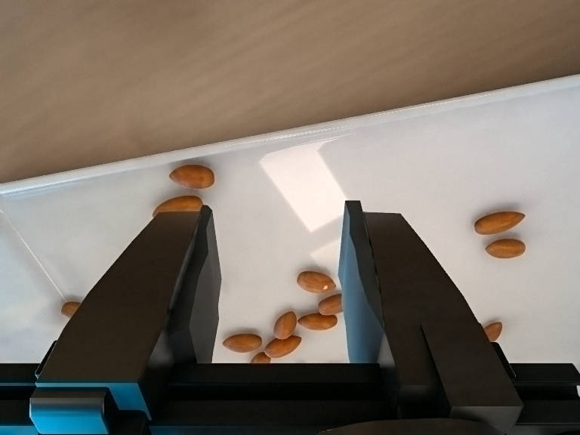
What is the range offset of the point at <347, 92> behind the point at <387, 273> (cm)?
approx. 7.7 cm

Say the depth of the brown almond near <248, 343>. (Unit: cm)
approx. 21.0 cm

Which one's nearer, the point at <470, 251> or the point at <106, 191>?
the point at <106, 191>

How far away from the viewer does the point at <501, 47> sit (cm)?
approx. 14.3 cm

